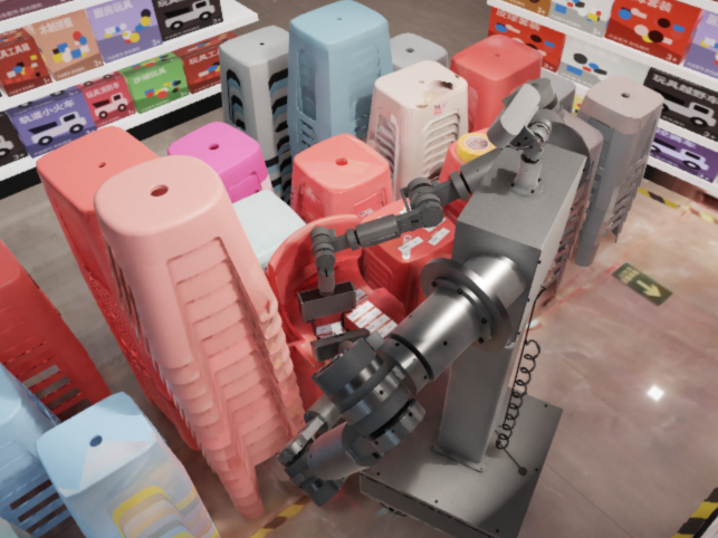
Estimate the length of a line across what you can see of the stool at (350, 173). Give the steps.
Physical span ≈ 37.2 cm
Edges: (291, 181), (389, 168)
Span in pixels = √((389 − 291)² + (181 − 168)²) = 99 px
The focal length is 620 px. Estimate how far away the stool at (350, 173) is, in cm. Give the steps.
Depth = focal length × physical span ÷ span in pixels = 620 × 37.2 ÷ 99 = 233.0 cm
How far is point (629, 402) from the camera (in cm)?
267.1
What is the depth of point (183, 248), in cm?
133.0
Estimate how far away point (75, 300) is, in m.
2.888
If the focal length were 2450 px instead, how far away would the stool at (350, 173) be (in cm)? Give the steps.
Depth = focal length × physical span ÷ span in pixels = 2450 × 37.2 ÷ 99 = 920.6 cm
